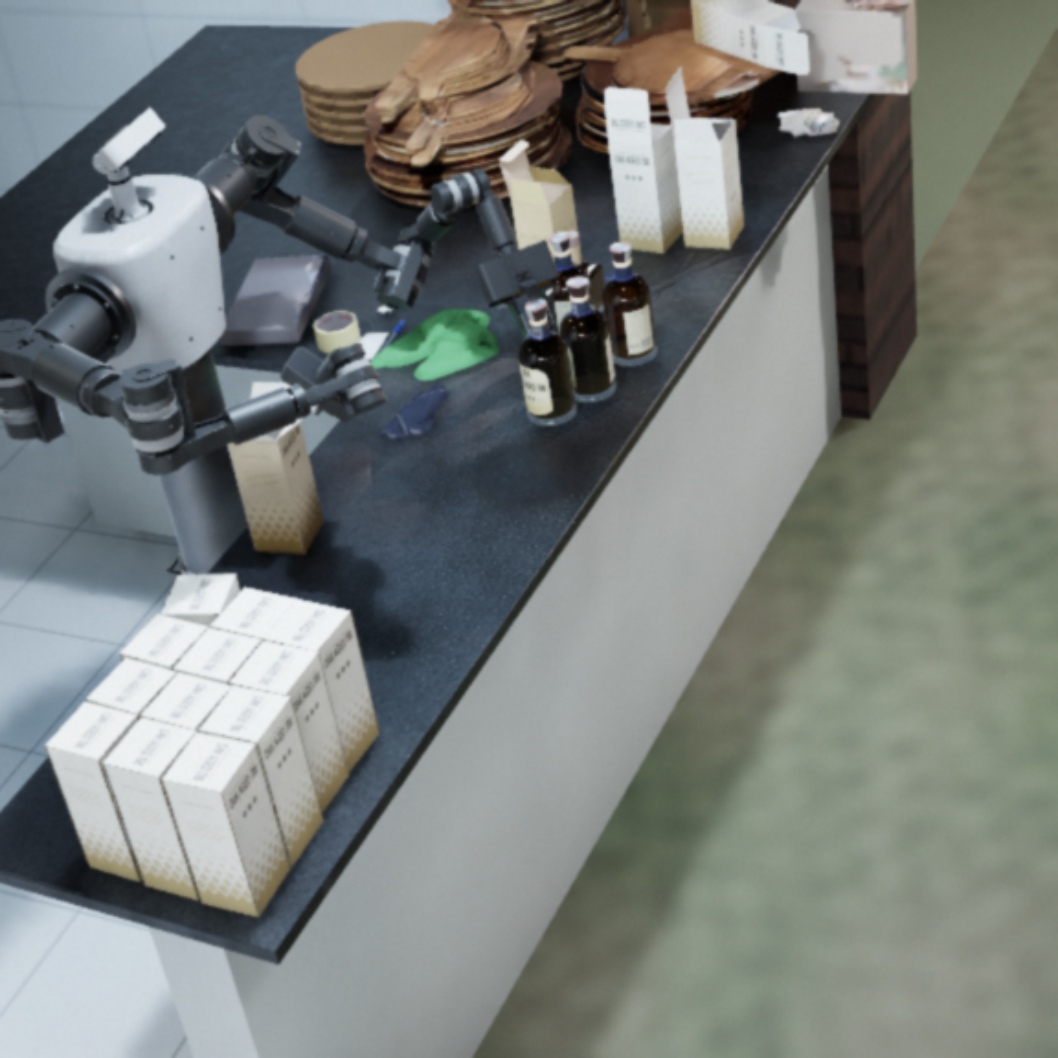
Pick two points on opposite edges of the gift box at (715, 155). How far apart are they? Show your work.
Real size ≈ 13.6 cm
Edge pixels: (676, 161), (738, 153)
Size in the image = √((738 - 676)² + (161 - 153)²) = 63 px
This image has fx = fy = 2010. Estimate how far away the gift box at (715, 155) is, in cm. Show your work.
Depth = focal length · real size / size in the image = 2010 · 13.6 / 63 = 433.9 cm
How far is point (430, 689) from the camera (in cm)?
327.1
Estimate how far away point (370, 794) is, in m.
3.10
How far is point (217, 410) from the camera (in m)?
3.76
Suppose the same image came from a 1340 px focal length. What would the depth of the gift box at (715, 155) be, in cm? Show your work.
Depth = focal length · real size / size in the image = 1340 · 13.6 / 63 = 289.3 cm
